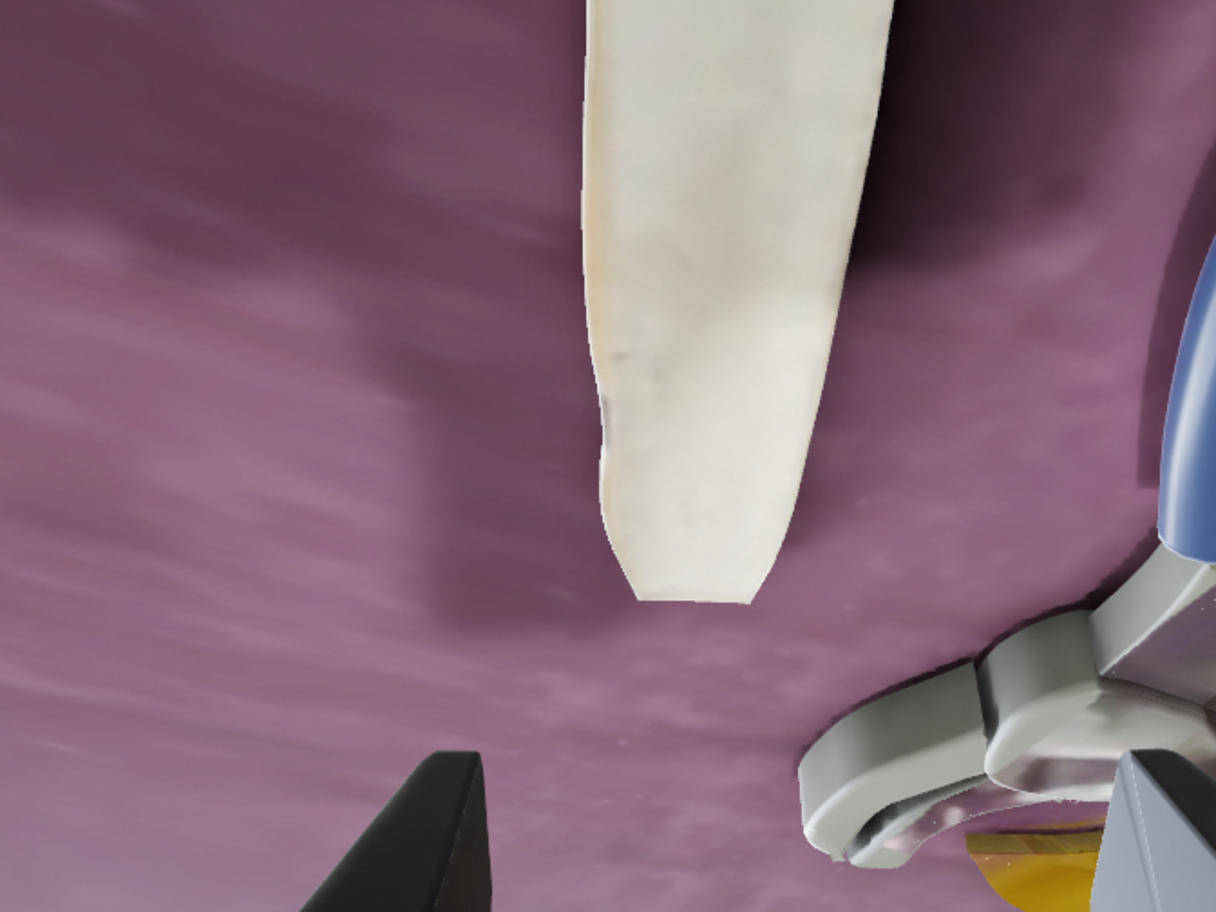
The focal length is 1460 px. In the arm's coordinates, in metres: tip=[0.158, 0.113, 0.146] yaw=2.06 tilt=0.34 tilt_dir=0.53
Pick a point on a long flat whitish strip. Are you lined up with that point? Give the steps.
Long flat whitish strip: pixel (726, 44)
Spot straight below the gripper: (737, 124)
Error right in the image ≈ -0.001 m
Error up in the image ≈ 0.009 m
Image right, in the arm's axes = (cos(yaw), sin(yaw)) = (cos(2.06), sin(2.06)) = (-0.470, 0.883)
Image up, in the arm's axes = (-sin(yaw), cos(yaw)) = (-0.883, -0.470)
Move = error right × image right + error up × image up = -0.001 × (-0.470, 0.883) + 0.009 × (-0.883, -0.470) = (-0.007, -0.005) m
New position = tip + move = (0.158, 0.113) + (-0.007, -0.005) = (0.151, 0.108) m
Length of the move = √((-0.007)² + (-0.005)²) = 0.009 m
Lined up (within 0.02 m)? 0.009 < 0.02, so yes
